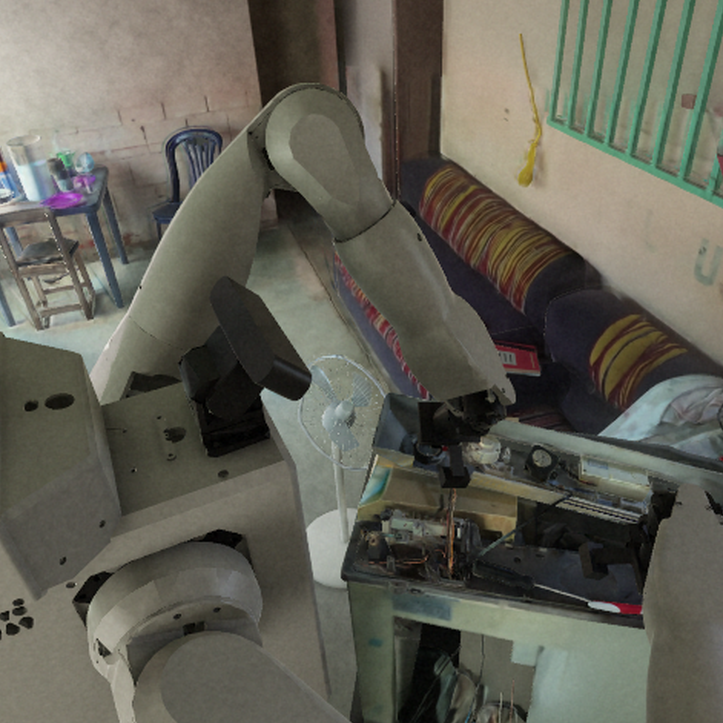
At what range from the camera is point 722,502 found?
1.111 meters

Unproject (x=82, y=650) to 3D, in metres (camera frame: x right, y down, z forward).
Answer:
(-0.257, 0.266, 0.597)

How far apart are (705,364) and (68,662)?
2120 mm

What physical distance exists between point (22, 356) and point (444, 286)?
1.582 ft

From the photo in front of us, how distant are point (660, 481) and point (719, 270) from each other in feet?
4.118

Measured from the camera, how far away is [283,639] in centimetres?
72.0

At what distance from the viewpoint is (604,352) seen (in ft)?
7.714

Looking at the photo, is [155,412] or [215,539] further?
[155,412]

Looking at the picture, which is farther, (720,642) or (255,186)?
(255,186)

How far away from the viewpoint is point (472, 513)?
3.493ft

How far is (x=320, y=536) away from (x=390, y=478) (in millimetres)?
1547

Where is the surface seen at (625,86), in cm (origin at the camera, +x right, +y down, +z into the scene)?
(95.5, -99.5, 231.5)

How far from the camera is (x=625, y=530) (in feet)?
4.431

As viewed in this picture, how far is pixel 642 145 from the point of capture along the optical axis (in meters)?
2.298

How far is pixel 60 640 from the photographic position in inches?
22.84

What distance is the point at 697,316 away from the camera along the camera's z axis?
2224mm

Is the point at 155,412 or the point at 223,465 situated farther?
the point at 155,412
